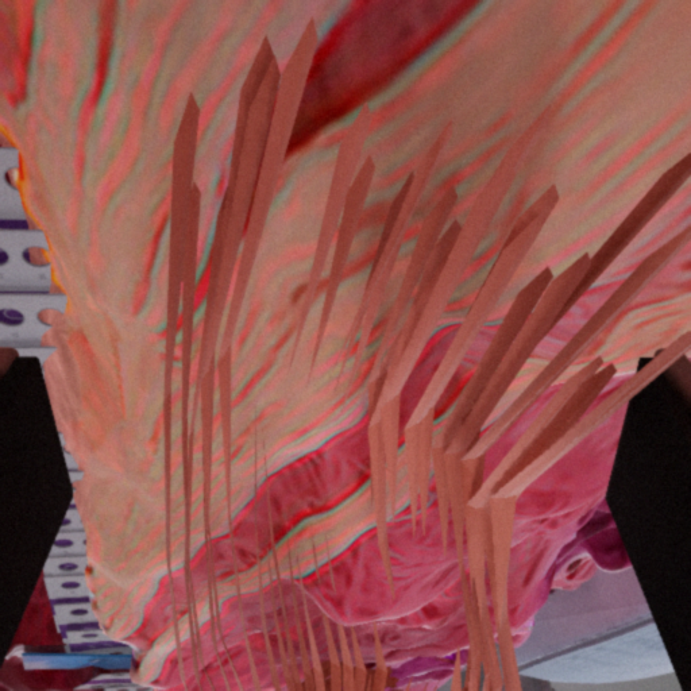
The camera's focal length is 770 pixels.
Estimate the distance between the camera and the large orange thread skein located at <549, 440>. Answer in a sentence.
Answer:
The depth is 13.8 centimeters.
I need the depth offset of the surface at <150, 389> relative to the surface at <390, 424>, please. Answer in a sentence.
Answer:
It's 6.7 centimeters farther away.
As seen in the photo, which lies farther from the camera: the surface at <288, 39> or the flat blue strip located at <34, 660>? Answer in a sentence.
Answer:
The flat blue strip located at <34, 660> is the farther one.
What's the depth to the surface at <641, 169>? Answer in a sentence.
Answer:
The depth is 14.9 centimeters.
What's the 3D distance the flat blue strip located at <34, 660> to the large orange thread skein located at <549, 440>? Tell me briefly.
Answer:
Straight line: 43.9 centimeters.
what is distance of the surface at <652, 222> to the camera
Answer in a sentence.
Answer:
The camera is 15.5 centimeters from the surface at <652, 222>.
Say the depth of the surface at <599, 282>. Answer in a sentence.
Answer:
The surface at <599, 282> sits about 17.0 centimeters away.
